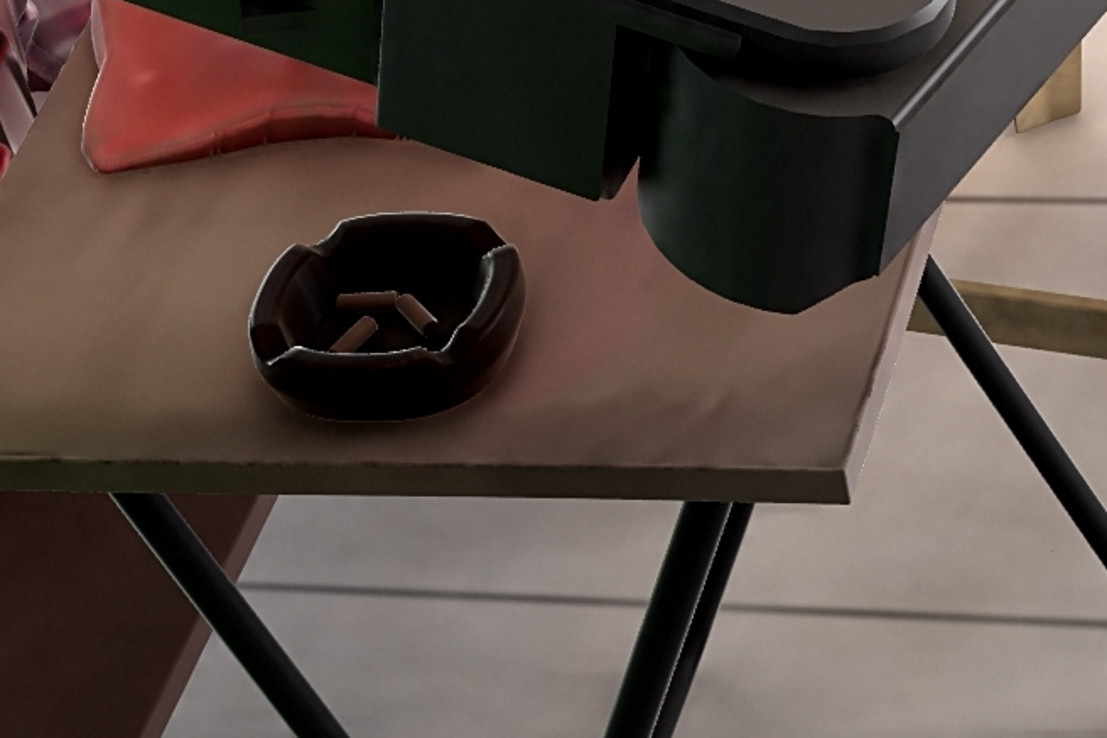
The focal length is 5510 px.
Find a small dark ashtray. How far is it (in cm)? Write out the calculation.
Position in the image: (397, 389)
Opposite edges: (250, 317), (523, 317)
Size in pixels = 523 − 250 = 273 px
Real size ≈ 10.4 cm
Depth = focal length × real size ÷ size in pixels = 5510 × 10.4 ÷ 273 = 209.9 cm
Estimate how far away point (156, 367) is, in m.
2.127
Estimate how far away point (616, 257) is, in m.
2.133
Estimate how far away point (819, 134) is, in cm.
163.3
